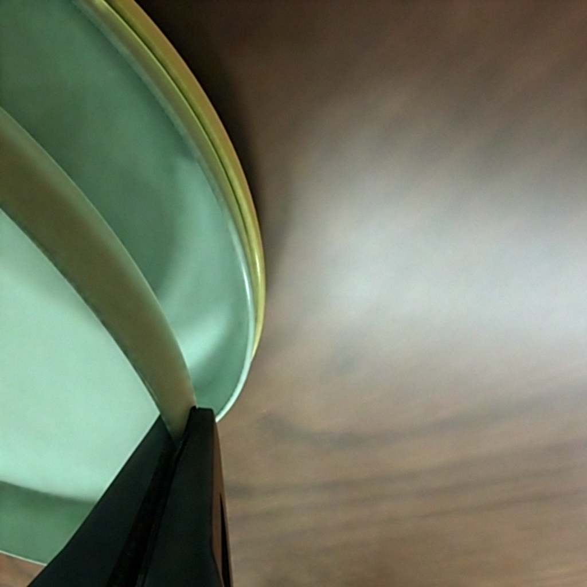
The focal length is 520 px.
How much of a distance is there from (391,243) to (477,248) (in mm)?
23

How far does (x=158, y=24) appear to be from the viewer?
125 millimetres

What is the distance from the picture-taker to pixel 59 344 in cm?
11.6

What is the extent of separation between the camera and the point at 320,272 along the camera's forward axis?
0.519 feet

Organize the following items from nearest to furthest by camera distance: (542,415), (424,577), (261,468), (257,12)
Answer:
(257,12)
(542,415)
(261,468)
(424,577)

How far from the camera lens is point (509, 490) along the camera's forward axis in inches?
7.80

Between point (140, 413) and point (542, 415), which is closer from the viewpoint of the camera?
point (140, 413)

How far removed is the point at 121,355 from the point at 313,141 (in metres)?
0.070

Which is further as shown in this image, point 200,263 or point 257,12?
point 200,263

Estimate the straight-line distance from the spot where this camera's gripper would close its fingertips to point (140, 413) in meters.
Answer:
0.027

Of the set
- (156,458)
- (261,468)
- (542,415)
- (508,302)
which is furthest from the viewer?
(261,468)

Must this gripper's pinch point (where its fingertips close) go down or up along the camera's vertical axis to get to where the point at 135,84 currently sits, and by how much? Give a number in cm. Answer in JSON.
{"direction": "up", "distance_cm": 7.7}

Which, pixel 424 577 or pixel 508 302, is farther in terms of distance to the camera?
pixel 424 577

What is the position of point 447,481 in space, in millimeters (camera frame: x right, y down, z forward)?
(61, 75, 206)

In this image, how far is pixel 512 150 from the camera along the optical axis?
12.0 cm

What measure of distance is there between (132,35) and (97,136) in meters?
0.035

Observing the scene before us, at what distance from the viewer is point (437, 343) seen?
0.163 m

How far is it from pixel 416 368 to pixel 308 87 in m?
0.096

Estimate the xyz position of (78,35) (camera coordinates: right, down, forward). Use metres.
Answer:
(-0.049, -0.059, 0.117)

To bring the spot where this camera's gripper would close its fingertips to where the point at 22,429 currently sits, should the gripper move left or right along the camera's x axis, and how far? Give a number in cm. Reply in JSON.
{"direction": "left", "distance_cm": 5.9}

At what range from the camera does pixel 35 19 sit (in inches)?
4.64

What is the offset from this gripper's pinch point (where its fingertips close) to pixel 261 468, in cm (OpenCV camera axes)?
(0.5, 5.4, 13.6)

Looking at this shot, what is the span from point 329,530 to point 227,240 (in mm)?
182

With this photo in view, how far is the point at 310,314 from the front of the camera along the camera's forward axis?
17.1 centimetres

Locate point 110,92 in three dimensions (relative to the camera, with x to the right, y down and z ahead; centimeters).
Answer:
(-4.4, -4.8, 12.4)

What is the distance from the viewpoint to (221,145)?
11.4 cm

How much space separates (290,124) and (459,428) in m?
0.121
